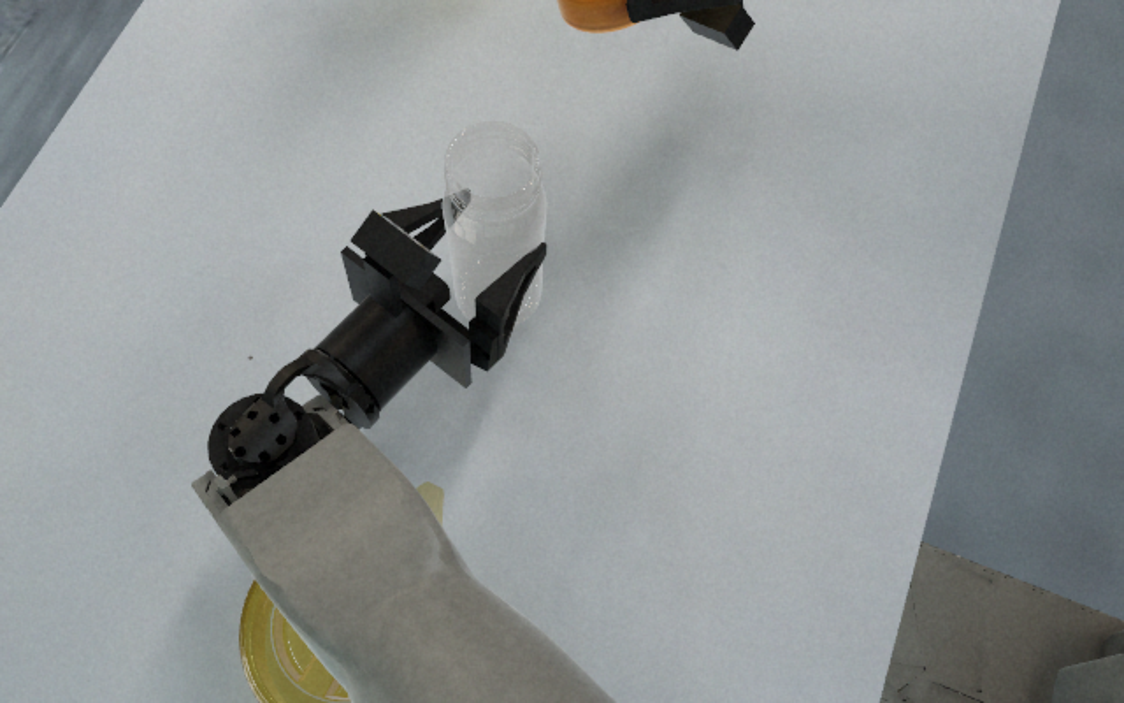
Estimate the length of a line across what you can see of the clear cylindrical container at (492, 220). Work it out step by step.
True span ~ 6.4 cm
Endpoints: (444, 220), (546, 220)
Span in pixels = 546 - 444 = 102 px
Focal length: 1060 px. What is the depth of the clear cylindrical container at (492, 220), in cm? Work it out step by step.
Depth = focal length * true span / span in pixels = 1060 * 6.4 / 102 = 66.5 cm
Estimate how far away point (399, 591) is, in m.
0.516
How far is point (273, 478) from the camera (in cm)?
58.3
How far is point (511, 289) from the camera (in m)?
0.665
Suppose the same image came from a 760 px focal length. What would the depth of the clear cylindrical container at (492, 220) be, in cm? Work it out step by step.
Depth = focal length * true span / span in pixels = 760 * 6.4 / 102 = 47.7 cm
